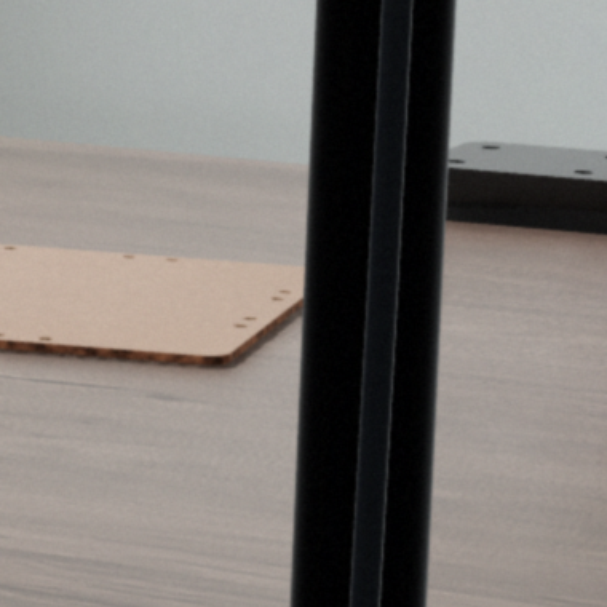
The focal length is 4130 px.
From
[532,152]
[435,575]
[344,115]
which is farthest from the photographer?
[532,152]

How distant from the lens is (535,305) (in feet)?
3.602

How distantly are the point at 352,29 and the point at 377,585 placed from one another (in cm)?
6.5

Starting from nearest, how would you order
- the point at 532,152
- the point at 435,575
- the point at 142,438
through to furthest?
the point at 435,575 → the point at 142,438 → the point at 532,152

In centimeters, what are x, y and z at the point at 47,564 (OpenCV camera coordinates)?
(-4.8, 4.9, 77.0)

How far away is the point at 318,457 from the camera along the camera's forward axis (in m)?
0.492

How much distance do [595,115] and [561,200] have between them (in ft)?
1.353

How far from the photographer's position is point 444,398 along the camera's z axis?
3.142 ft

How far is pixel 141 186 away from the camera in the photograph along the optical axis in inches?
51.09

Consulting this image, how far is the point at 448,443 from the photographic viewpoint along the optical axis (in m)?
0.904

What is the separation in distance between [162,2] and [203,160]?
348 millimetres

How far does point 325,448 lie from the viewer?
49.1 centimetres

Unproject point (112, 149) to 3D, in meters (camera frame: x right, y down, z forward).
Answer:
(-0.064, -0.052, 1.386)

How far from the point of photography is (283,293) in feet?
3.542

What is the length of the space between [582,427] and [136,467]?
0.389ft

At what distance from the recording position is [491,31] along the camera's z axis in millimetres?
1657

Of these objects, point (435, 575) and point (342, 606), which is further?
point (435, 575)

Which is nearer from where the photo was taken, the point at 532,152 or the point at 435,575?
the point at 435,575

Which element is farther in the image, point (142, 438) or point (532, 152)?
point (532, 152)

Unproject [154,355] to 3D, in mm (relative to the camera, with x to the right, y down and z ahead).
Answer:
(-36, 12, 984)

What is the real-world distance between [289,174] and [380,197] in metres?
0.862

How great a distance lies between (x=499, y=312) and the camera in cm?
108.5
